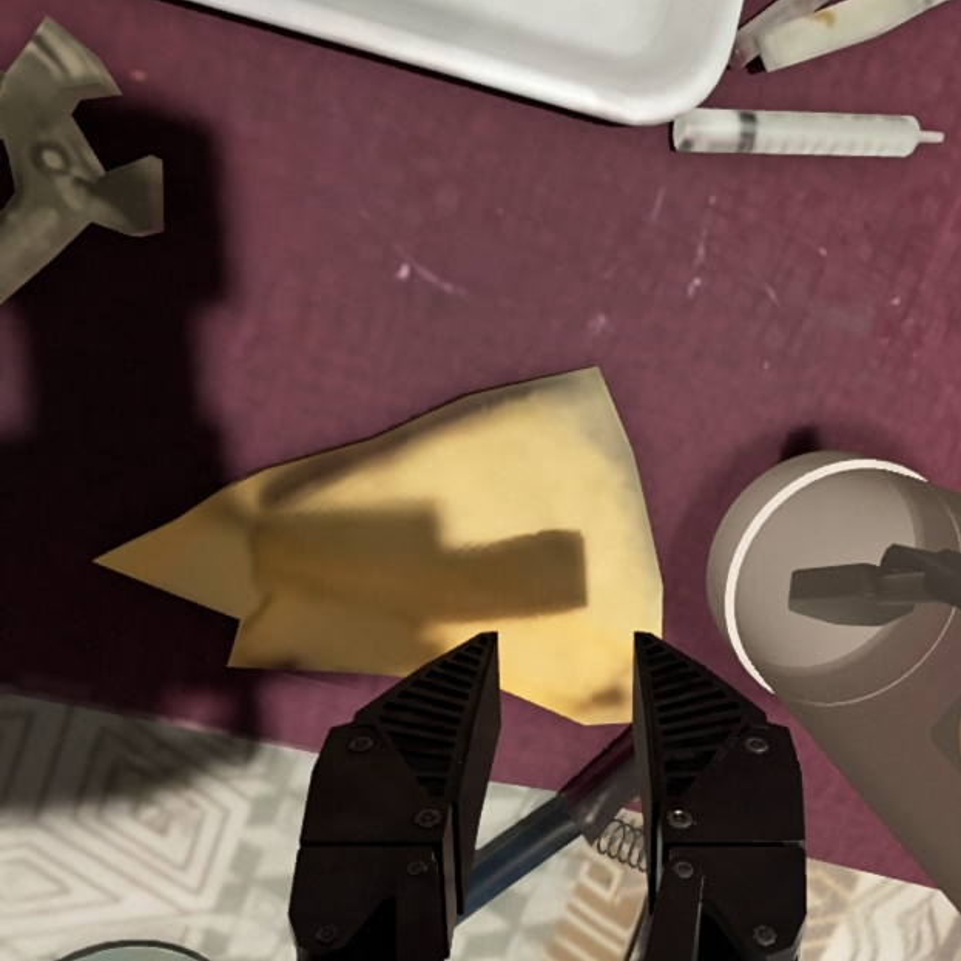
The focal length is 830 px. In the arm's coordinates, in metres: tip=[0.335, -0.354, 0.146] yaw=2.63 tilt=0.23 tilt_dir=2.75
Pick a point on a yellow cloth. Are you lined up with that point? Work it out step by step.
Yellow cloth: at (423, 548)
Where the gripper would land: (522, 572)
Error right in the image ≈ -0.033 m
Error up in the image ≈ 0.011 m
Image right, in the arm's axes = (cos(yaw), sin(yaw)) = (cos(2.63), sin(2.63)) = (-0.872, 0.490)
Image up, in the arm's axes = (-sin(yaw), cos(yaw)) = (-0.490, -0.872)
Move = error right · image right + error up · image up = -0.033 · (-0.872, 0.490) + 0.011 · (-0.490, -0.872) = (0.023, -0.026) m
New position = tip + move = (0.335, -0.354) + (0.023, -0.026) = (0.358, -0.380) m
Distance to move = √(0.023² + (-0.026)²) = 0.035 m
Lined up (within 0.02 m)? 0.035 ≥ 0.02, so no
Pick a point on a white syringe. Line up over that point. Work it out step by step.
White syringe: at (833, 138)
Where the gripper would land: (522, 572)
Error right in the image ≈ 0.111 m
Error up in the image ≈ 0.145 m
Image right, in the arm's axes = (cos(yaw), sin(yaw)) = (cos(2.63), sin(2.63)) = (-0.872, 0.490)
Image up, in the arm's axes = (-sin(yaw), cos(yaw)) = (-0.490, -0.872)
Move = error right · image right + error up · image up = 0.111 · (-0.872, 0.490) + 0.145 · (-0.490, -0.872) = (-0.168, -0.072) m
New position = tip + move = (0.335, -0.354) + (-0.168, -0.072) = (0.167, -0.426) m
Distance to move = √((-0.168)² + (-0.072)²) = 0.183 m
Lined up already (within 0.02 m)? 0.183 ≥ 0.02, so no
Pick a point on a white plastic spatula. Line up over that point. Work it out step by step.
White plastic spatula: at (838, 26)
Where the gripper would land: (522, 572)
Error right in the image ≈ 0.111 m
Error up in the image ≈ 0.180 m
Image right, in the arm's axes = (cos(yaw), sin(yaw)) = (cos(2.63), sin(2.63)) = (-0.872, 0.490)
Image up, in the arm's axes = (-sin(yaw), cos(yaw)) = (-0.490, -0.872)
Move = error right · image right + error up · image up = 0.111 · (-0.872, 0.490) + 0.180 · (-0.490, -0.872) = (-0.185, -0.103) m
New position = tip + move = (0.335, -0.354) + (-0.185, -0.103) = (0.150, -0.457) m
Distance to move = √((-0.185)² + (-0.103)²) = 0.212 m
Lined up already (within 0.02 m)? 0.212 ≥ 0.02, so no
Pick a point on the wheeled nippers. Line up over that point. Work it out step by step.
Wheeled nippers: at (580, 809)
Where the gripper would land: (522, 572)
Error right in the image ≈ 0.021 m
Error up in the image ≈ -0.102 m
Image right, in the arm's axes = (cos(yaw), sin(yaw)) = (cos(2.63), sin(2.63)) = (-0.872, 0.490)
Image up, in the arm's axes = (-sin(yaw), cos(yaw)) = (-0.490, -0.872)
Move = error right · image right + error up · image up = 0.021 · (-0.872, 0.490) + (-0.102) · (-0.490, -0.872) = (0.032, 0.099) m
New position = tip + move = (0.335, -0.354) + (0.032, 0.099) = (0.367, -0.255) m
Distance to move = √(0.032² + 0.099²) = 0.104 m
Lined up already (within 0.02 m)? 0.104 ≥ 0.02, so no
